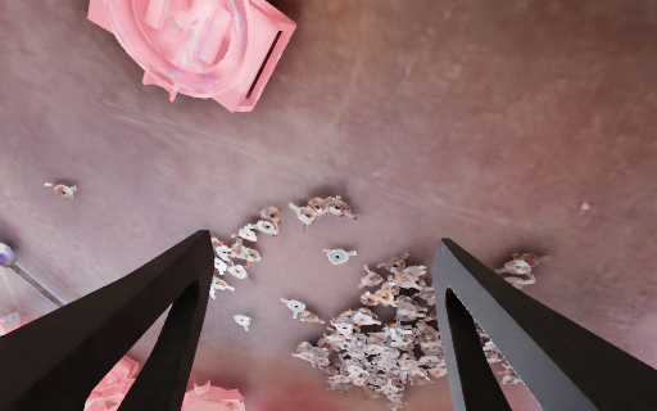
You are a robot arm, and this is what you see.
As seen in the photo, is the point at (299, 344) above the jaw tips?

no

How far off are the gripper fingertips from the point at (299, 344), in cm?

13.3 cm

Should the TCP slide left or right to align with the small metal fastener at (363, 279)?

right

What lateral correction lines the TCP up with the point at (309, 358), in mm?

left 10 mm

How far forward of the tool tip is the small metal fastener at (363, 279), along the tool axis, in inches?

1.6 in

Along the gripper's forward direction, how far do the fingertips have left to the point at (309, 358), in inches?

1.5 in

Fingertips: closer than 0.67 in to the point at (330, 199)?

no

